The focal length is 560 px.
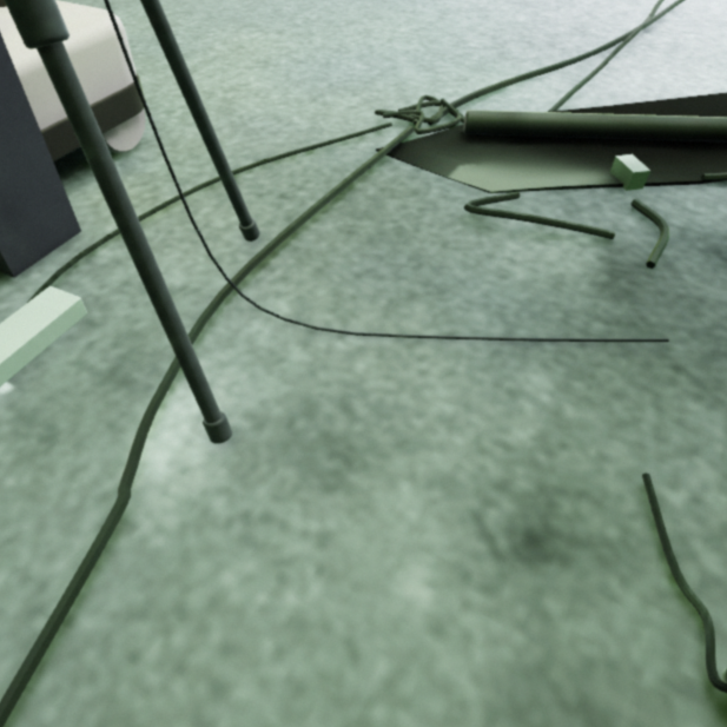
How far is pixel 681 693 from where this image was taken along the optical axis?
0.48 m

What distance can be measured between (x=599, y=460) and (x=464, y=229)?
0.46 meters

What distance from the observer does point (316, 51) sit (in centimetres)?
150.9

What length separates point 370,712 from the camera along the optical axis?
46.5 cm

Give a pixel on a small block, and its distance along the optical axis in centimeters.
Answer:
(638, 176), 102.7 centimeters

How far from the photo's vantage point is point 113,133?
1.07 meters

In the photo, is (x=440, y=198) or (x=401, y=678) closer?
(x=401, y=678)

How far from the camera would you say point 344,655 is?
1.621 ft

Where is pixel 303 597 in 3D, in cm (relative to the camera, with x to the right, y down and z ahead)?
(-5.8, 22.3, 52.8)

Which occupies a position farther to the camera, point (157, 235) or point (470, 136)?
point (470, 136)

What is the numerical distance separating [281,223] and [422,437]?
48.8 centimetres

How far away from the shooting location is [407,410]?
0.69 meters

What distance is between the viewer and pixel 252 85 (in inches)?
53.27

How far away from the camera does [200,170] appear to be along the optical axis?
107.6 centimetres

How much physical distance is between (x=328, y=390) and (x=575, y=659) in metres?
0.38

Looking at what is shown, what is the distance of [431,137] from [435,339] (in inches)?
22.98

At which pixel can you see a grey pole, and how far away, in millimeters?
(580, 130), 1139 millimeters

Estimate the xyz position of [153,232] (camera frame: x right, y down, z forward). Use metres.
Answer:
(-0.352, -0.219, 0.933)

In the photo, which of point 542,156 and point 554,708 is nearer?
point 554,708
